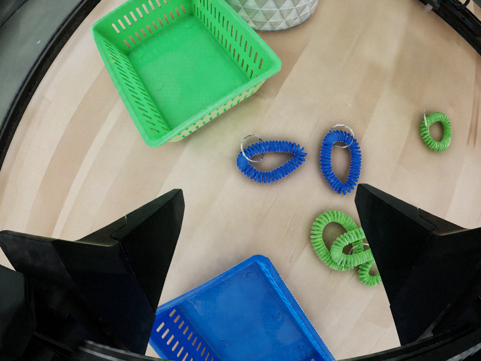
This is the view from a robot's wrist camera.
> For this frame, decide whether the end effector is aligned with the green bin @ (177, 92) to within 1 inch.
no
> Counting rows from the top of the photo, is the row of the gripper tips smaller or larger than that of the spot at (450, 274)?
smaller
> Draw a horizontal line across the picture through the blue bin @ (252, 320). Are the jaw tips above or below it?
above
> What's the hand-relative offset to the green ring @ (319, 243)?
2.0 inches to the right; 3.2 inches down; 2.4 inches forward
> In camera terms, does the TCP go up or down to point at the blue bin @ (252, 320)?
down
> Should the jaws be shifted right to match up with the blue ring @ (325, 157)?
yes
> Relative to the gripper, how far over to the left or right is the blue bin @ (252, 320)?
0.2 inches to the left
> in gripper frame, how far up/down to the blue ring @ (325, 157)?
0.8 inches down
